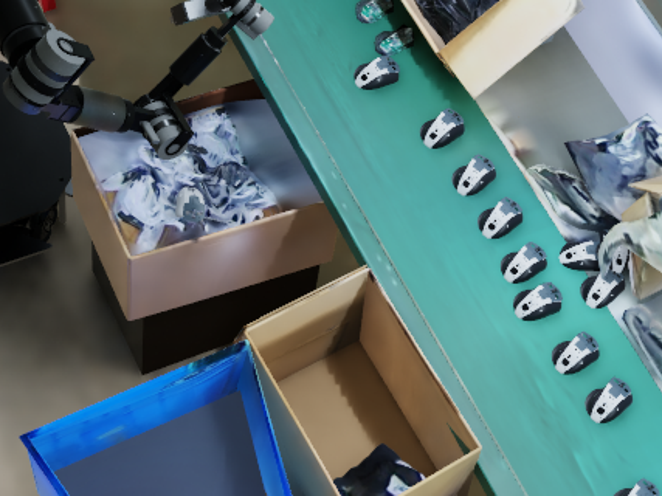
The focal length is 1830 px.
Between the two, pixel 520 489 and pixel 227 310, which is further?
pixel 227 310

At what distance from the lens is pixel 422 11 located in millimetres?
4415

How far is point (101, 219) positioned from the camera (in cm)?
437.8

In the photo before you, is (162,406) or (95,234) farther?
(95,234)

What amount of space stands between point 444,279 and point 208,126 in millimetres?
787

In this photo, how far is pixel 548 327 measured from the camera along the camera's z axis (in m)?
4.084

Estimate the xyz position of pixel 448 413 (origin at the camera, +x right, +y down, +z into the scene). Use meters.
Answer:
(0.254, 0.355, 3.936)

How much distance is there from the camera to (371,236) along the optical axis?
4.163 m

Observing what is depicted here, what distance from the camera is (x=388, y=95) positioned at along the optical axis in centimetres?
439.2

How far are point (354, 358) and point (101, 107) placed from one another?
0.866 metres

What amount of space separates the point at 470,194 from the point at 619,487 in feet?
2.581

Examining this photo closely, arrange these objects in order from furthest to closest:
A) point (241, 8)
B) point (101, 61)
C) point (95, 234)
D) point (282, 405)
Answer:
1. point (101, 61)
2. point (95, 234)
3. point (241, 8)
4. point (282, 405)

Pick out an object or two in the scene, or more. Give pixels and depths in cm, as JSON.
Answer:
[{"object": "computer mouse", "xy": [530, 307], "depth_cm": 407.8}]

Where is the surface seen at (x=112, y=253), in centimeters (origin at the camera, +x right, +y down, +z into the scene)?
(-52.2, 1.3, 437.9)

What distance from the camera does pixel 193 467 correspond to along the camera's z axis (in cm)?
391.2

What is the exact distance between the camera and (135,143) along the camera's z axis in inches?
173.76

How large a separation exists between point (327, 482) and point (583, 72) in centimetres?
133.1

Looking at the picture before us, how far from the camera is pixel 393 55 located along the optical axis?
445.9cm
